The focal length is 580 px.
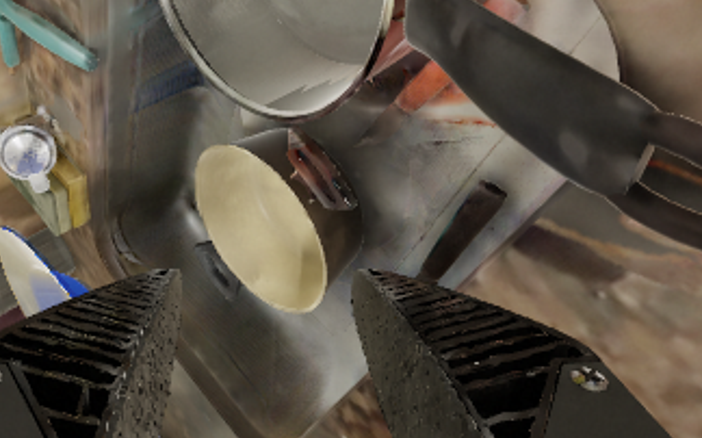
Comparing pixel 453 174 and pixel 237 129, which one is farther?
pixel 237 129

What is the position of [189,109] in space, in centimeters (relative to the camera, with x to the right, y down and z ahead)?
(-16.9, -11.4, 58.5)

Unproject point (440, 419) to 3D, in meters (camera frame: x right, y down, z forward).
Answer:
(0.012, 0.029, 0.091)

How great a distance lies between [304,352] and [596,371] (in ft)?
1.966

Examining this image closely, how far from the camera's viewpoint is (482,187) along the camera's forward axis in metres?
0.400

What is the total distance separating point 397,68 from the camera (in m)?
0.411

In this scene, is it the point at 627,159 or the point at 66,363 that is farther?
the point at 627,159

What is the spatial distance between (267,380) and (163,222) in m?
0.224

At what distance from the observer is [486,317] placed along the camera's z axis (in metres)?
0.113

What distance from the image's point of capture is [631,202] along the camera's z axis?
0.186 meters

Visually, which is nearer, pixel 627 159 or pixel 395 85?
pixel 627 159

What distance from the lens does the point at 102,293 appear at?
10.8 centimetres

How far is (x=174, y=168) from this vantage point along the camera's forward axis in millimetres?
655

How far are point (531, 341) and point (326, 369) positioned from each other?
580mm

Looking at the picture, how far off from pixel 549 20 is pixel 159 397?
30.2cm

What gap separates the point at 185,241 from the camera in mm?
699

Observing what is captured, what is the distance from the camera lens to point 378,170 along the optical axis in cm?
47.2
